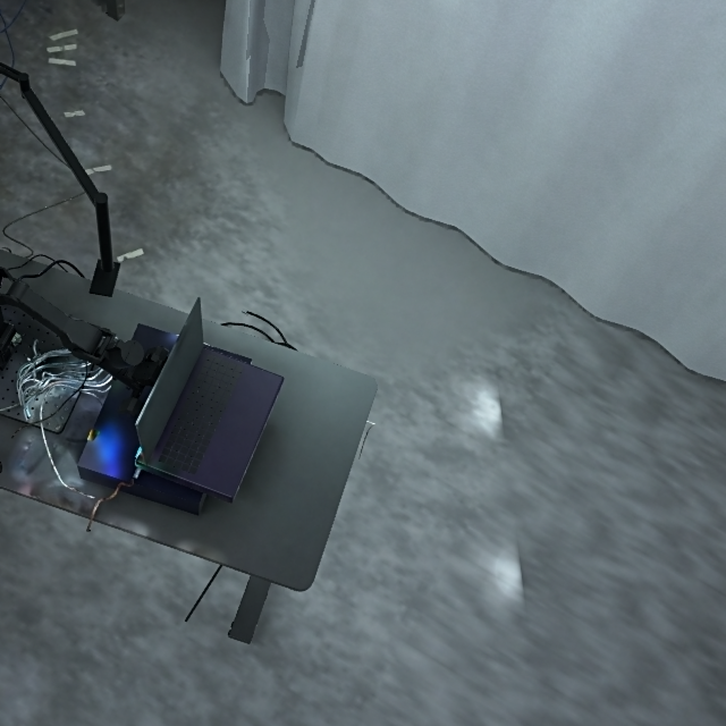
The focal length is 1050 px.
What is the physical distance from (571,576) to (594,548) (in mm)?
140

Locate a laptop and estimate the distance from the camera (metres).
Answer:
[185, 444], 2.467 metres

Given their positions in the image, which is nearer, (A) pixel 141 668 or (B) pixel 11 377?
(B) pixel 11 377

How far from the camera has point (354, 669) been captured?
10.786 feet

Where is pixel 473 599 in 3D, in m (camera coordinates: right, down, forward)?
(0.364, 0.779, 3.452)

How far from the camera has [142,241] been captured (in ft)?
12.57

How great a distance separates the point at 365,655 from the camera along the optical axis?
3314 millimetres

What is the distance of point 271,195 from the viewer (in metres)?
4.01

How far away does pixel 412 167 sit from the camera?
384.7 cm

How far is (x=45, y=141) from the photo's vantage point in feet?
12.96

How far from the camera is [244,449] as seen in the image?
2484mm

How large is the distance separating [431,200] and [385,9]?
826 mm

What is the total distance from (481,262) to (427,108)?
0.72 meters

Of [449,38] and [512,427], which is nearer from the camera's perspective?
[449,38]

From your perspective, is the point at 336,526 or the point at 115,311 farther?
the point at 336,526

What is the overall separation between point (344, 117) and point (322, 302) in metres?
0.68

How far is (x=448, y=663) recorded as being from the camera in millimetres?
3347

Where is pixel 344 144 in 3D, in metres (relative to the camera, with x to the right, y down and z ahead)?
(-0.071, -0.828, 3.975)
